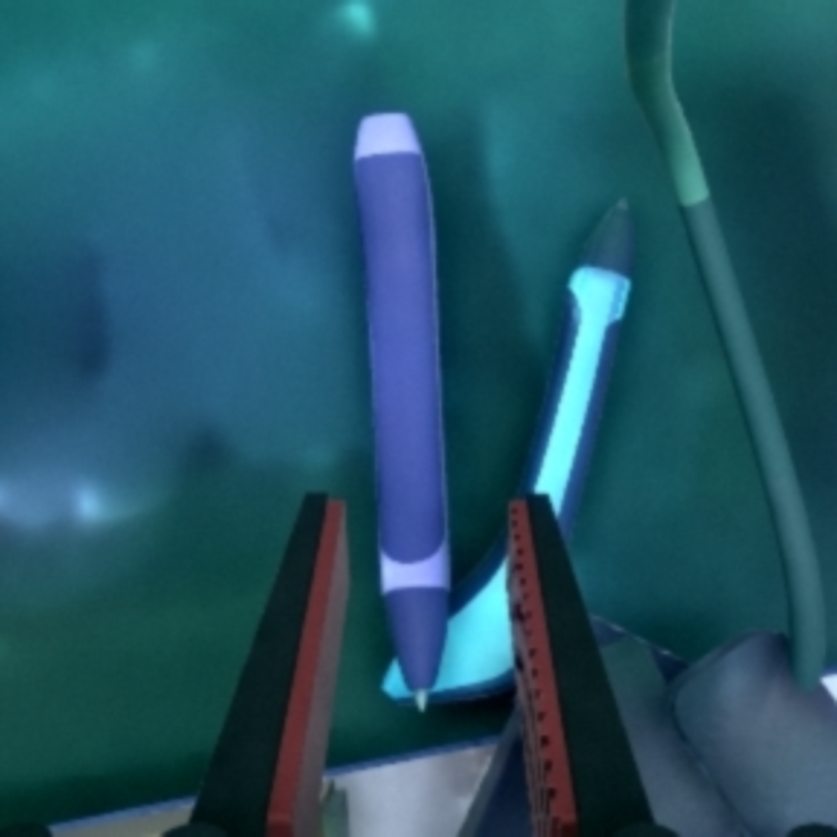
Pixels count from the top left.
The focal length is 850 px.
Query: On which side, left or right, of the fingers is the light blue pen at (x=597, y=265)?
Result: right
Query: How far is it from the fingertips to the surface at (x=759, y=451)? No need to be exact.
Result: 9cm
Query: Tell me how the hand must move, in its own frame, to be at the surface at (x=797, y=617). No need to be exact.
Result: right by 9cm, down by 3cm and forward by 2cm
Query: how about the light blue pen at (x=597, y=265), up or down from the tool axis in the gripper cam?
Result: up
